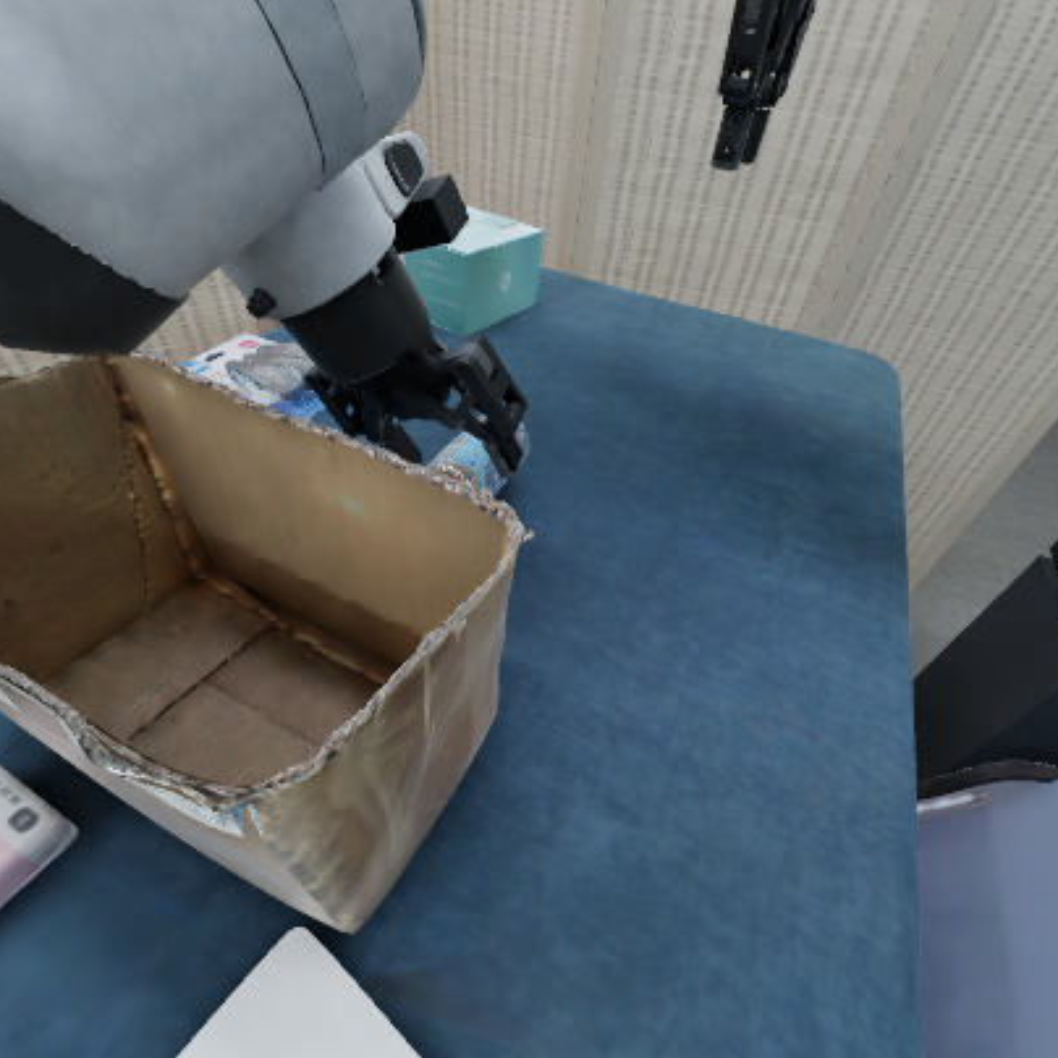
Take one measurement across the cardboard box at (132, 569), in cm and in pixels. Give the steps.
Actual size ~ 15.3 cm
Endpoints: (29, 732), (244, 395)
Apparent size = sqrt((244 - 29)**2 + (732 - 395)**2) = 400 px
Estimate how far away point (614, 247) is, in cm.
115.4
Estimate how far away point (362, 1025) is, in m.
0.21
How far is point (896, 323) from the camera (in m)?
1.11
